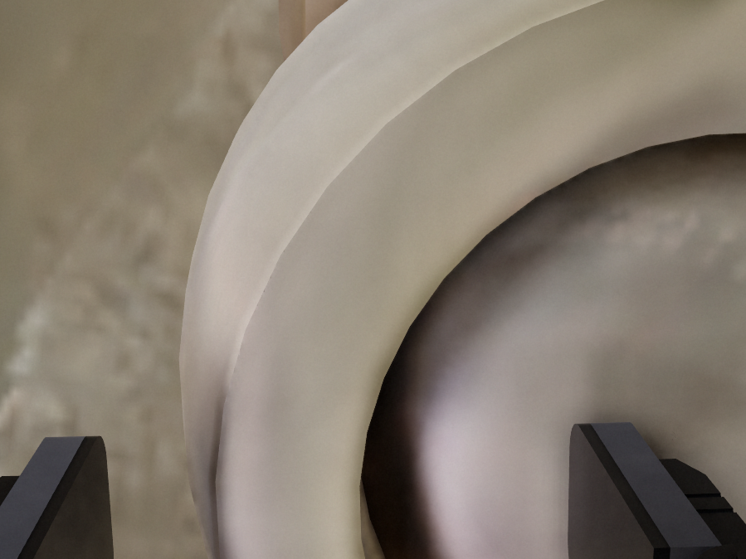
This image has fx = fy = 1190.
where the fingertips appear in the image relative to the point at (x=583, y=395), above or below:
Below.
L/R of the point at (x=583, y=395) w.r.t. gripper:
Right.
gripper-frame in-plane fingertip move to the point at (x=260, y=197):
Left: 1.0 cm; up: 3.8 cm.
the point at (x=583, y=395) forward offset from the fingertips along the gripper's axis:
1.2 cm.
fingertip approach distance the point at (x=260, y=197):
0.8 cm.
